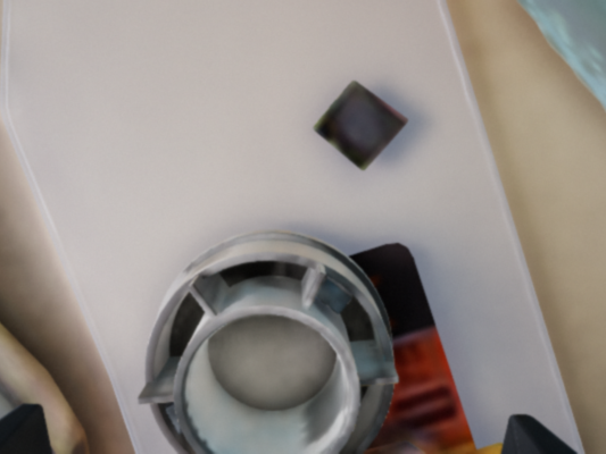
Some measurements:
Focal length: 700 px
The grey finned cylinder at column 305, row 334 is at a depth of 14.8 centimeters.
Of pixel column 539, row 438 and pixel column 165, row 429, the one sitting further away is pixel column 165, row 429.
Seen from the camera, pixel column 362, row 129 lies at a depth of 14.4 centimeters.
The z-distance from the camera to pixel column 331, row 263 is 13.3 centimeters.
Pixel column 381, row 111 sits 14.3 centimeters from the camera.
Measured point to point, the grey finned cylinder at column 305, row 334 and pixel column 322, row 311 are 2.1 centimeters apart.
